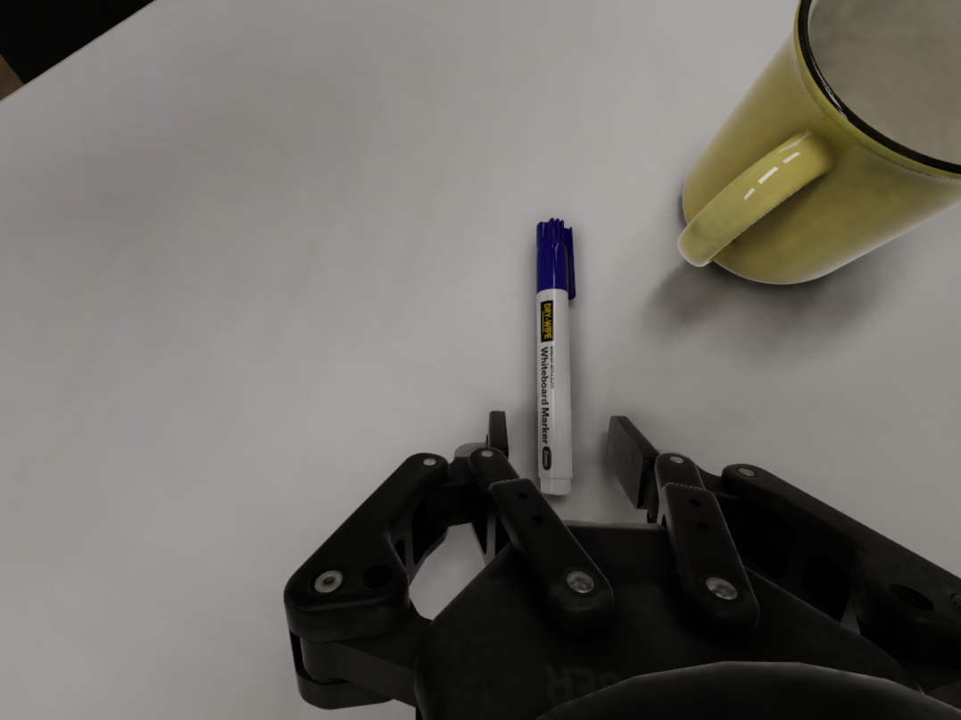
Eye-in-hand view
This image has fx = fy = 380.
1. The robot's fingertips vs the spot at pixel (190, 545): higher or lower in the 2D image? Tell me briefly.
In the 2D image, the robot's fingertips appear higher than the spot at pixel (190, 545).
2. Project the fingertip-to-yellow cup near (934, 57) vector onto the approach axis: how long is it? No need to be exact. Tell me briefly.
Roughly 0.02 m ahead of the tips.
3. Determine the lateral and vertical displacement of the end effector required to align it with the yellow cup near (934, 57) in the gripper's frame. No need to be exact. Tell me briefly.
It needs 0.14 m right and 0.15 m up.
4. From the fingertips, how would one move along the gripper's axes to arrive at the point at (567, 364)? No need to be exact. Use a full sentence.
The move is 0.01 m right, 0.03 m up and 0.01 m forward.
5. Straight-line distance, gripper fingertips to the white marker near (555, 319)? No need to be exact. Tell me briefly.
roughly 0.05 m
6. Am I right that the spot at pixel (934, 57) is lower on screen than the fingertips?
No.
